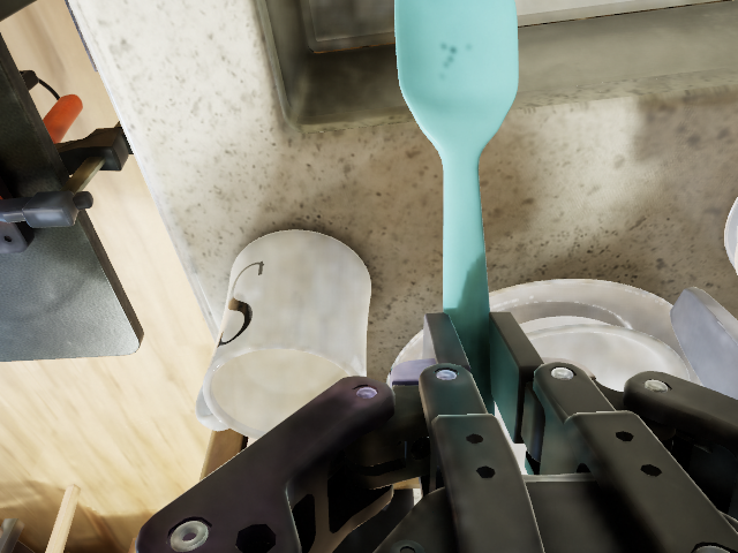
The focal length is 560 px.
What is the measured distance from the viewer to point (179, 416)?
1.901 metres

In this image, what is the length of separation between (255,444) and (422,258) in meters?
0.294

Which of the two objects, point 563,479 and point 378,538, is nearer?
point 563,479

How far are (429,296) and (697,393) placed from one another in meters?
0.293

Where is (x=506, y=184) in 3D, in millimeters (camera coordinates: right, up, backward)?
(85, 57, -348)

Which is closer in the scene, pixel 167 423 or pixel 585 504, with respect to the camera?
pixel 585 504

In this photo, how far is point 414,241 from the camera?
0.376m

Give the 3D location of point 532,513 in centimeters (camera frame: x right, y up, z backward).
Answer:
(2.3, -3.3, -7.9)

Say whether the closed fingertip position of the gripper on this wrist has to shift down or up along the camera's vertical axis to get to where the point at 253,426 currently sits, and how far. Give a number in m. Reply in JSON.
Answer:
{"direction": "down", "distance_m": 0.074}

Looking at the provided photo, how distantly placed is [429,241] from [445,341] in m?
0.234

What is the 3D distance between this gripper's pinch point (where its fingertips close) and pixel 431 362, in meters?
0.032

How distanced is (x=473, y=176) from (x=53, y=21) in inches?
47.78

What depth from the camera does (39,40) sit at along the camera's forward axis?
111.2cm

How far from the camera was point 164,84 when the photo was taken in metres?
0.308

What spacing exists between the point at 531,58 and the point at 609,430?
0.348 m

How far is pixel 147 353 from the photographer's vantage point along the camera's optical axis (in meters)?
1.698

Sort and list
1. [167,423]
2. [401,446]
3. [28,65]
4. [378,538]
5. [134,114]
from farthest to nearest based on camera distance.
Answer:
[167,423] > [28,65] > [378,538] > [134,114] > [401,446]

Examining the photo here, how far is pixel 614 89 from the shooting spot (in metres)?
0.328

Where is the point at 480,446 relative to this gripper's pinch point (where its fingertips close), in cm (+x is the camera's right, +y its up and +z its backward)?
(-1.1, -0.8, 7.8)

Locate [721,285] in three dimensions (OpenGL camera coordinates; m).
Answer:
(0.250, -0.006, -0.400)

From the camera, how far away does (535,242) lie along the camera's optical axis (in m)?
0.376

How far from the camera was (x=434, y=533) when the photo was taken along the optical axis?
0.084m

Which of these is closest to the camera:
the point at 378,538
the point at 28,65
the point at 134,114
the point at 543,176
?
the point at 134,114

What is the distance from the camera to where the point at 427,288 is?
40.3 cm

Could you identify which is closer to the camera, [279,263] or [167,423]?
[279,263]

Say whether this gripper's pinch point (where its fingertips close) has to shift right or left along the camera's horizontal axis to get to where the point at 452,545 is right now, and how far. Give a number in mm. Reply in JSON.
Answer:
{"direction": "left", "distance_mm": 17}
